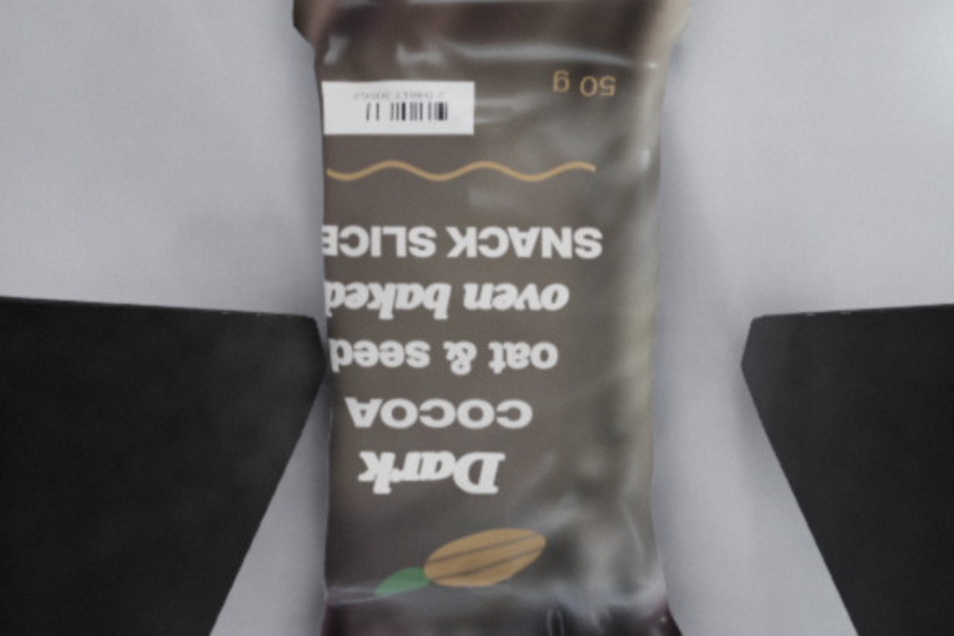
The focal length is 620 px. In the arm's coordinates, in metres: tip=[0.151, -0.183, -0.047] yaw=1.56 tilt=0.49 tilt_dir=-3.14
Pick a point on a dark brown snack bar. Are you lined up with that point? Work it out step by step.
Dark brown snack bar: pixel (507, 139)
Spot straight below the gripper: (534, 328)
Offset right in the image ≈ -0.004 m
Offset up in the image ≈ 0.034 m
Image right, in the arm's axes = (cos(yaw), sin(yaw)) = (cos(1.56), sin(1.56)) = (0.011, 1.000)
Image up, in the arm's axes = (-sin(yaw), cos(yaw)) = (-1.000, 0.011)
Move = offset right × image right + offset up × image up = -0.004 × (0.011, 1.000) + 0.034 × (-1.000, 0.011) = (-0.034, -0.004) m
New position = tip + move = (0.151, -0.183) + (-0.034, -0.004) = (0.117, -0.187) m
Length of the move = √((-0.034)² + (-0.004)²) = 0.034 m
Lined up (within 0.02 m)? 0.034 ≥ 0.02, so no
